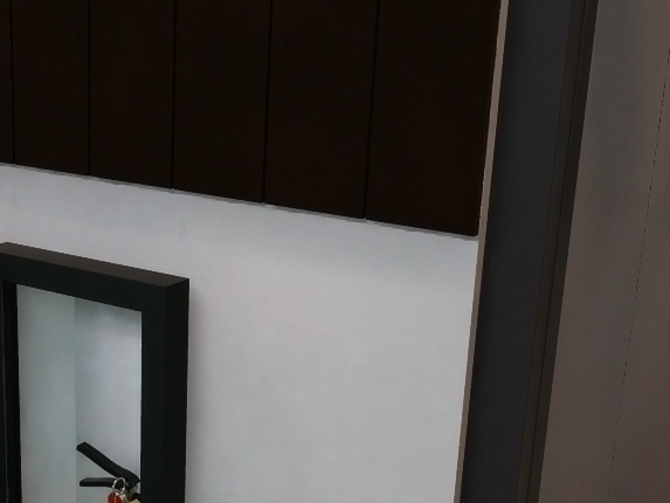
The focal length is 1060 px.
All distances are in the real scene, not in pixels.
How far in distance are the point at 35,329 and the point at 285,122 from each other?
1.676 ft

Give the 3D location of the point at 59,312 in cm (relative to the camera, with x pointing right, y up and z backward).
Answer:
(-38.6, -8.6, -145.6)

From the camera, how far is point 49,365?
1455 millimetres

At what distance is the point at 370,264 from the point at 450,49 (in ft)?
0.80

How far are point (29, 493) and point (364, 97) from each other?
2.517 ft

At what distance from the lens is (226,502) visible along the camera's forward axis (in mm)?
1295

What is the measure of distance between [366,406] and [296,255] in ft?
0.61

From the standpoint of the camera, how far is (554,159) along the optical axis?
1.05 meters

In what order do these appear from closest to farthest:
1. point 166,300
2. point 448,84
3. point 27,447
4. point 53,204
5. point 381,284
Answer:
point 448,84 < point 381,284 < point 166,300 < point 53,204 < point 27,447

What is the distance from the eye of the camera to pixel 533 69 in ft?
3.43

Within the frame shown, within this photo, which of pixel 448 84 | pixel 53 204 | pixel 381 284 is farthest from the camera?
pixel 53 204

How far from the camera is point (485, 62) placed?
1032 millimetres

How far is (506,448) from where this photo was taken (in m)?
1.13

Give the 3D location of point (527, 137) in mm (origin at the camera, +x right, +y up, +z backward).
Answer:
(190, 112, -1060)

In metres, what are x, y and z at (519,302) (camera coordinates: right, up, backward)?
(0.189, -0.052, -1.096)

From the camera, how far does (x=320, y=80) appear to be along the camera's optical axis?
111.6 centimetres

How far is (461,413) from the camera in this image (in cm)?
112.6

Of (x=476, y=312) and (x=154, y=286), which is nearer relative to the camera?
(x=476, y=312)

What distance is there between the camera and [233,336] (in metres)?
1.24

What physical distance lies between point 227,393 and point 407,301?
0.892 ft

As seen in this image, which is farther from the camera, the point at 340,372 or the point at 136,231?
the point at 136,231

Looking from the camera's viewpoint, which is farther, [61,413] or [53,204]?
[61,413]

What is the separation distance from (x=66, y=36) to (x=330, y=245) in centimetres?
41.7
